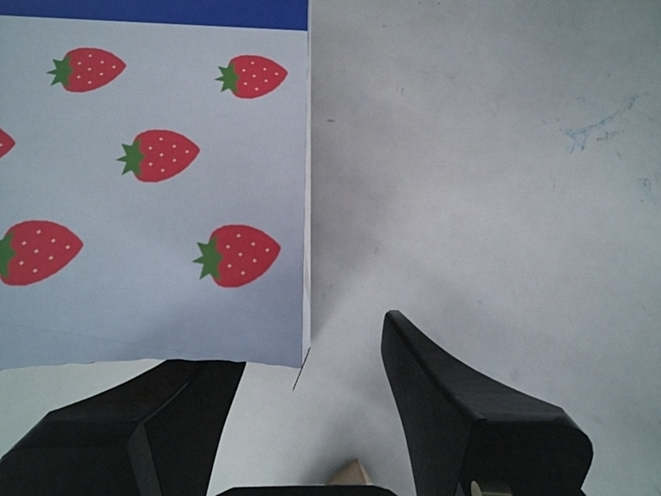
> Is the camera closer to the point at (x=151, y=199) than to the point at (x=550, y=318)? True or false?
True.
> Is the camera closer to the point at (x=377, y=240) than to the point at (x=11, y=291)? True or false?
False.
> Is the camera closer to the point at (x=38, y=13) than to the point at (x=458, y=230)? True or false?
True.
